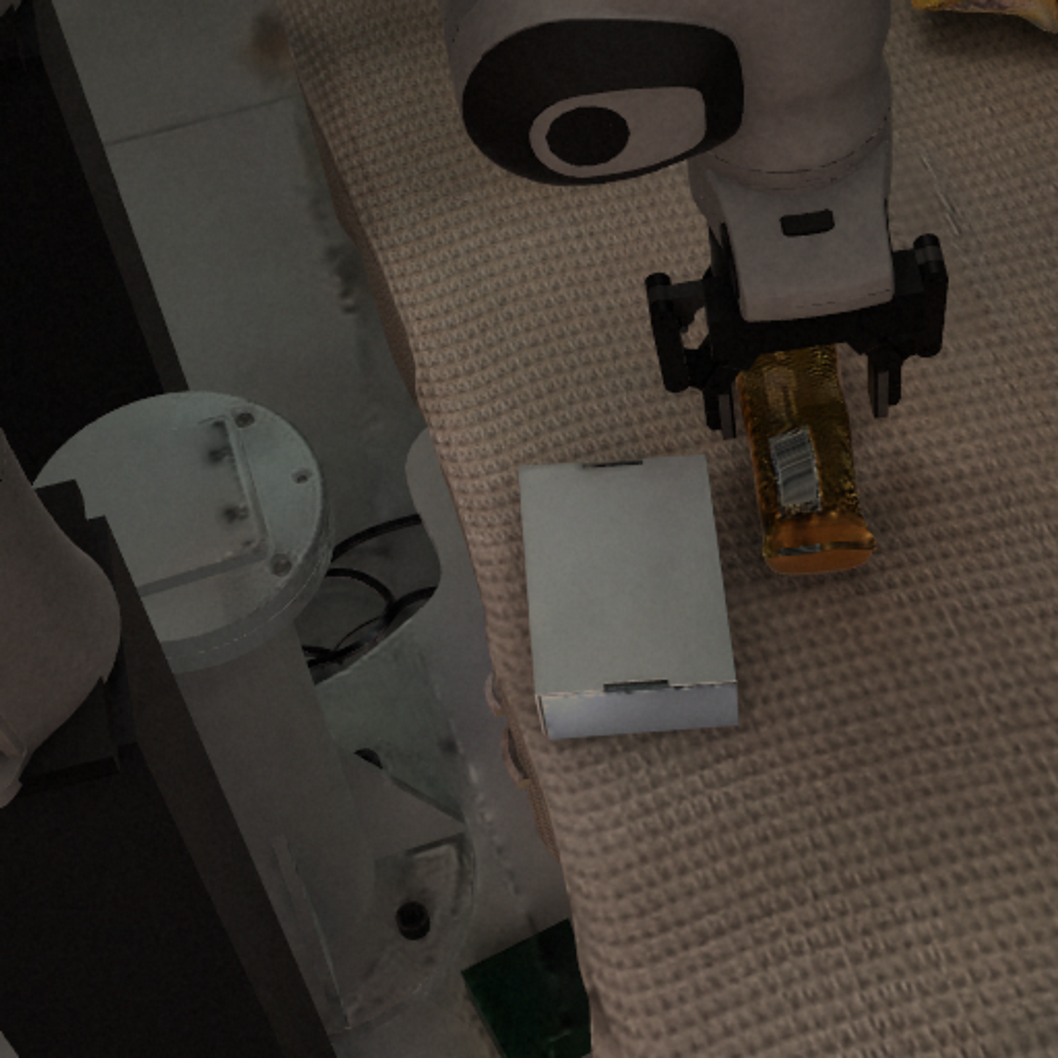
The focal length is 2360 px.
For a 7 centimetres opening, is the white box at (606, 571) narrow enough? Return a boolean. False
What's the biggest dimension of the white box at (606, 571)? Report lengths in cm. About 14 centimetres.
